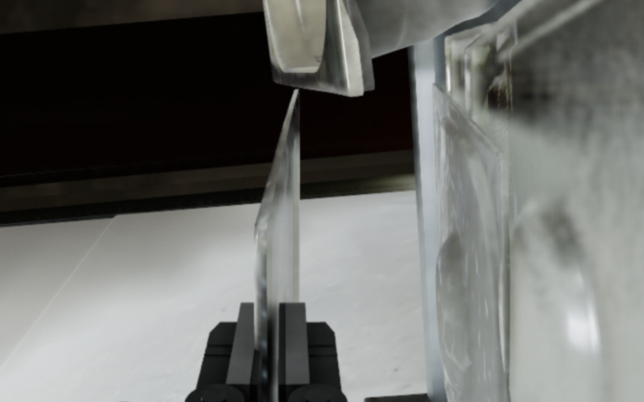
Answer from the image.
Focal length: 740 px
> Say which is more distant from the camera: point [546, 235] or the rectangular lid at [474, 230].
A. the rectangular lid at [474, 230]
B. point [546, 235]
A. the rectangular lid at [474, 230]
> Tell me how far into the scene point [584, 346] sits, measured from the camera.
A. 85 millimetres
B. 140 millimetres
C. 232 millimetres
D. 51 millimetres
C. 232 millimetres
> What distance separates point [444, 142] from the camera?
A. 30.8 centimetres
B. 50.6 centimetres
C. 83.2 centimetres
B. 50.6 centimetres
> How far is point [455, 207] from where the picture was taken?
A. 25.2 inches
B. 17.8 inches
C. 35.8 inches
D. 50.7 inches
B. 17.8 inches
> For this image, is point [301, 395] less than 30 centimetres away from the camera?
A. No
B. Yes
B. Yes
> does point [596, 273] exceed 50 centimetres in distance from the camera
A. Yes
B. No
B. No
